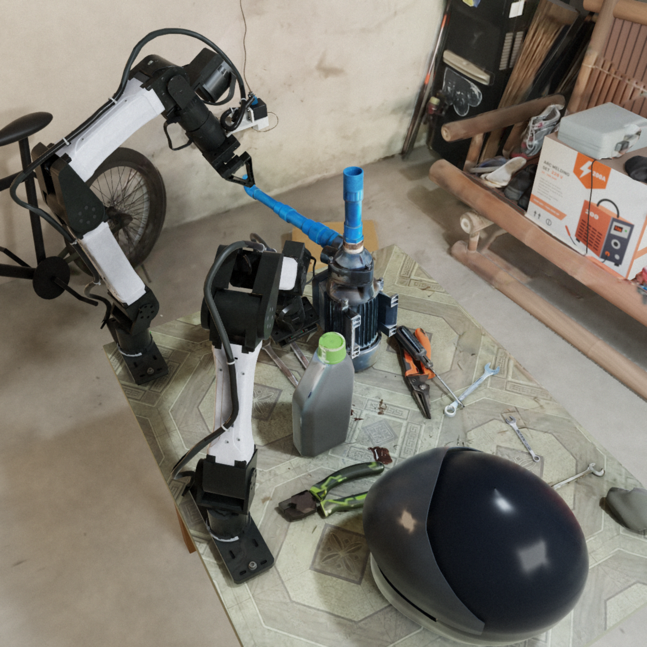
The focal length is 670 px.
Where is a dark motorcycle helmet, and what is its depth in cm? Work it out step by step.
Location: (451, 516)
Endpoints: (367, 493), (579, 600)
Size in pixels = √((579 - 367)² + (600 - 493)²) = 237 px
Real size ≈ 30.0 cm
Depth = focal length × real size / size in pixels = 670 × 30.0 / 237 = 84.8 cm
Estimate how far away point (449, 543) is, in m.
0.834
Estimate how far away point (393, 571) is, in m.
0.884
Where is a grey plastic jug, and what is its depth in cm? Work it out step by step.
Location: (311, 397)
Endpoints: (291, 399), (351, 406)
Size in pixels = √((351 - 291)² + (406 - 399)²) = 60 px
Real size ≈ 10.6 cm
Depth = focal length × real size / size in pixels = 670 × 10.6 / 60 = 118.4 cm
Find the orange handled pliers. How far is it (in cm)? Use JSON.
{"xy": [420, 387], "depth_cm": 130.8}
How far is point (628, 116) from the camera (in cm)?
217.6
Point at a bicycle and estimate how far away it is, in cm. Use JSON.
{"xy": [129, 160], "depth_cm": 261.0}
